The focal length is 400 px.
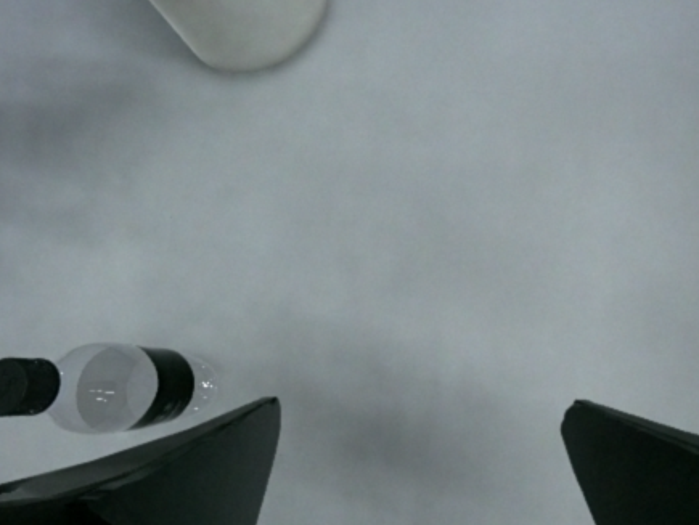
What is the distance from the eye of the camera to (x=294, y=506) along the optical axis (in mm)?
309

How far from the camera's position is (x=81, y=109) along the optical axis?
497 mm

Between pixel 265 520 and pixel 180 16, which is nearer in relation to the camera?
pixel 265 520

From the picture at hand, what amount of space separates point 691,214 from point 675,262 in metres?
0.04

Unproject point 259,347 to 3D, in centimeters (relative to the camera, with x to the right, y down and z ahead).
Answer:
(-7.7, 7.8, 35.9)

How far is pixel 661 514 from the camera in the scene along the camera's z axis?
0.07 meters

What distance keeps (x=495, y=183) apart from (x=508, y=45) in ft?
0.47

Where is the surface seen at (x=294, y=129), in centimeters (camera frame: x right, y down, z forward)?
(-4.9, -12.7, 42.1)

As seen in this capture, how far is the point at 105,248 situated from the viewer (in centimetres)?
43.3

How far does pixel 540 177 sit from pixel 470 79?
120 mm

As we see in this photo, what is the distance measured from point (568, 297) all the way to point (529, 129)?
0.519 feet

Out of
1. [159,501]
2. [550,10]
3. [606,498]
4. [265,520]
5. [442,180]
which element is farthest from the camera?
[550,10]

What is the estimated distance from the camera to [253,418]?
0.10 meters

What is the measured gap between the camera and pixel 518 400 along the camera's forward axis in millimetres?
291

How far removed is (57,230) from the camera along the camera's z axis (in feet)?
1.49

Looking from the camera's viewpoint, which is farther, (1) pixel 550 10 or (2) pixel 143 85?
(2) pixel 143 85

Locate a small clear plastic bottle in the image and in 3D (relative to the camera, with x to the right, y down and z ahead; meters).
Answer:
(94,403), at (-0.146, 0.084, 0.242)

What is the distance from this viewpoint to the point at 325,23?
0.45 metres
